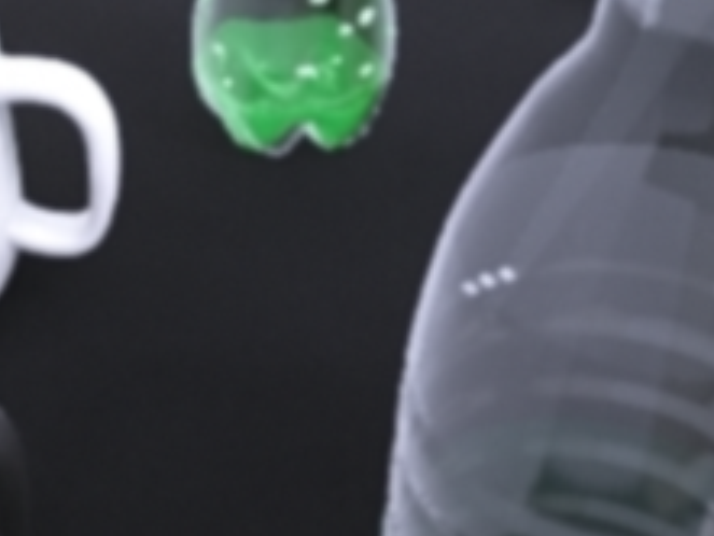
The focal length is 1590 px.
Input: Tell me how far into the scene the spot at 153,389 sits, measured from the camera. Give it in m.
Output: Roughly 0.424 m
Input: Is it the spot at 140,66 or the spot at 40,531 that's farther from the camera?
Output: The spot at 140,66
Input: Where along the depth axis is the spot at 185,208, counting from the camera? Give it in m.
Output: Roughly 0.487 m
Input: Estimate the camera's range to the spot at 340,531. Give it in m.
Output: Roughly 0.390 m
Input: Now find how far the spot at 163,385 is from the spot at 43,308. Give it in m.
Output: Roughly 0.047 m
Input: How far away does the spot at 43,308 sit from the point where this was shot? Give it in m.
Output: Roughly 0.445 m
